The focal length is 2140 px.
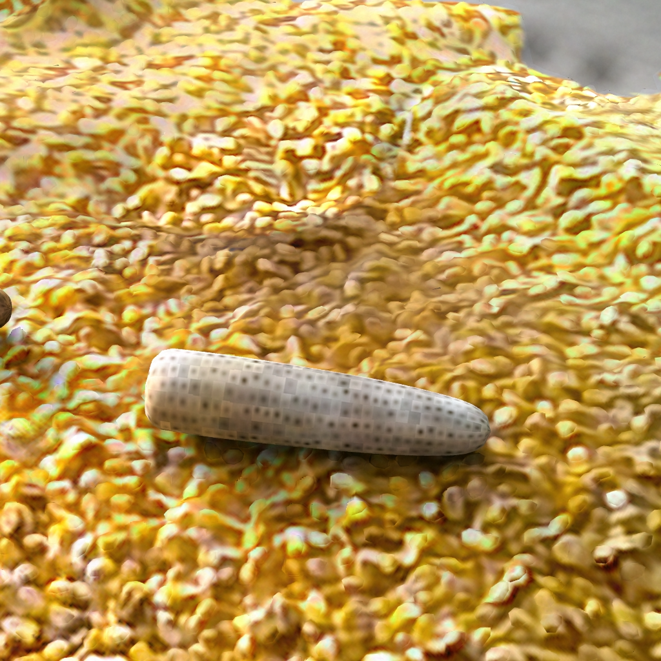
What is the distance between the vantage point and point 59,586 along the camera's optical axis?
833mm

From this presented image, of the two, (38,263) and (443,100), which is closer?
(38,263)

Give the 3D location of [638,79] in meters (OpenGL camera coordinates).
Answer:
(0.159, 0.129, -1.101)

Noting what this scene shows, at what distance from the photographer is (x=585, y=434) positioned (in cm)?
86.9

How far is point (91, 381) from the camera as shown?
0.888 metres

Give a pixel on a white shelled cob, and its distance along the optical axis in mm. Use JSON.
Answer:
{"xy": [436, 419], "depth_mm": 843}

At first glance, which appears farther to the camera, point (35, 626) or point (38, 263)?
point (38, 263)

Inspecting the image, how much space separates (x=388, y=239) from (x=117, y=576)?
23.1cm

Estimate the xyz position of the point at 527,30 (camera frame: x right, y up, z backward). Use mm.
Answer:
(103, 157, -1122)

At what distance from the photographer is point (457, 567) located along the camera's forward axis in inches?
32.81

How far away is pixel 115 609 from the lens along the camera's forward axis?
0.829 metres

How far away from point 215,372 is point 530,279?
0.591 ft

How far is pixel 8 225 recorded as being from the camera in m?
0.985

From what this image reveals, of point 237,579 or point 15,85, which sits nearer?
point 237,579

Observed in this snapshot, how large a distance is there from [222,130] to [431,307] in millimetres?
174

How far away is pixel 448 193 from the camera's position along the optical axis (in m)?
1.010

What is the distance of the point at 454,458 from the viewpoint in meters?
0.861

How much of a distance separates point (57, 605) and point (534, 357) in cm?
22.3
